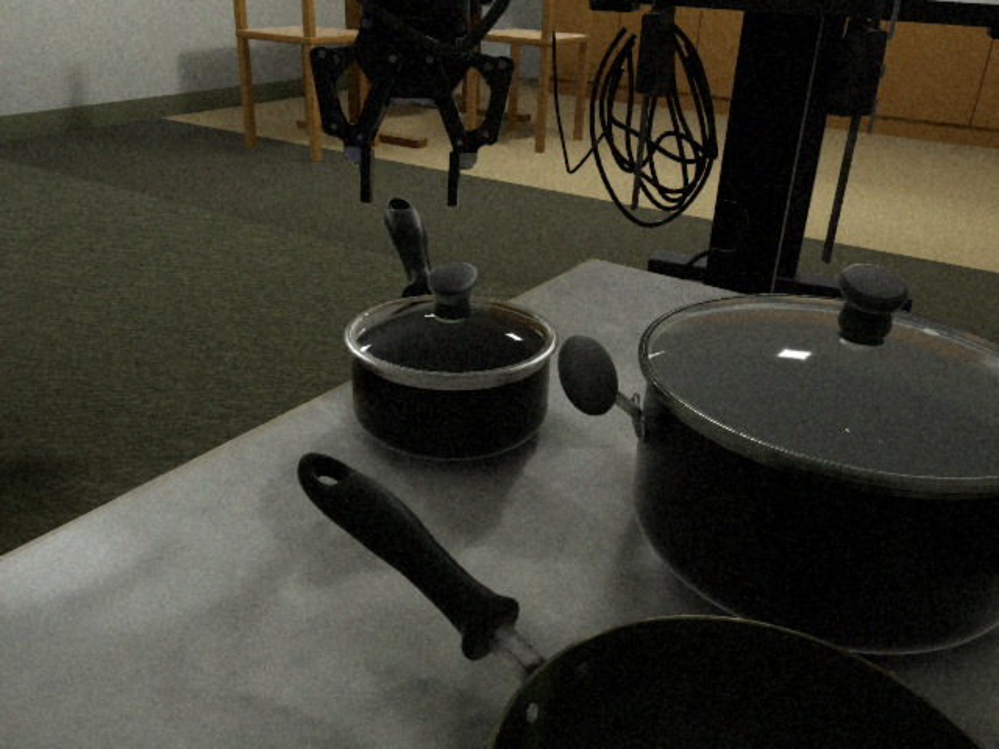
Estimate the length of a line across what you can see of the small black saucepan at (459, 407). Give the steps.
Actual size ~ 13.7 cm
Edges: (353, 405), (547, 410)
Size in pixels = sqrt((547 - 353)**2 + (410 - 405)**2) = 194 px
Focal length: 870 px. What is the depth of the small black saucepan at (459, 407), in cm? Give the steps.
Distance = focal length * actual size / size in pixels = 870 * 13.7 / 194 = 61.4 cm
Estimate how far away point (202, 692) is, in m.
0.41
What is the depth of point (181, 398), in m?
1.61
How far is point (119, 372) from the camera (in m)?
1.70
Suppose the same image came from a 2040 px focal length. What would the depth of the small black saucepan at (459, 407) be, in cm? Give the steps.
Distance = focal length * actual size / size in pixels = 2040 * 13.7 / 194 = 144.1 cm
